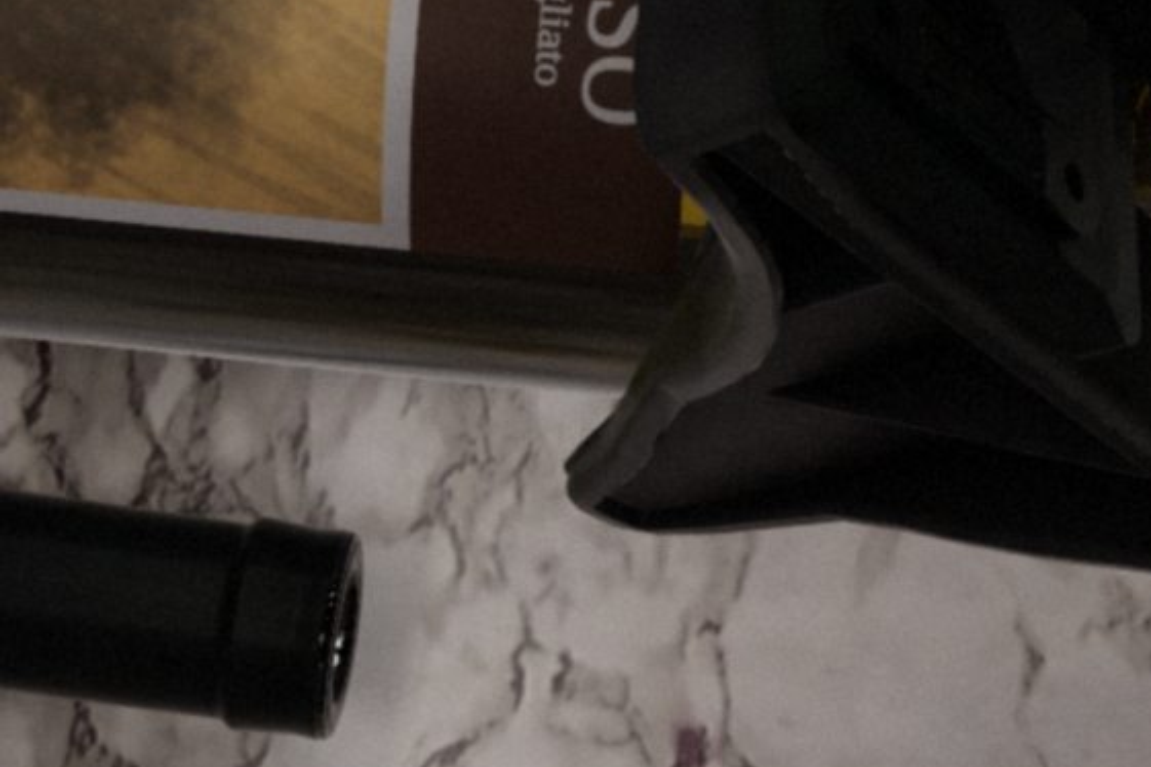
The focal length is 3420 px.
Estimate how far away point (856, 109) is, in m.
0.248
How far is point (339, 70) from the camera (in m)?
0.325
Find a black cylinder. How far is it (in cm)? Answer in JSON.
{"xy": [146, 573], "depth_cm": 46.6}
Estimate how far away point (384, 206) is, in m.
0.330
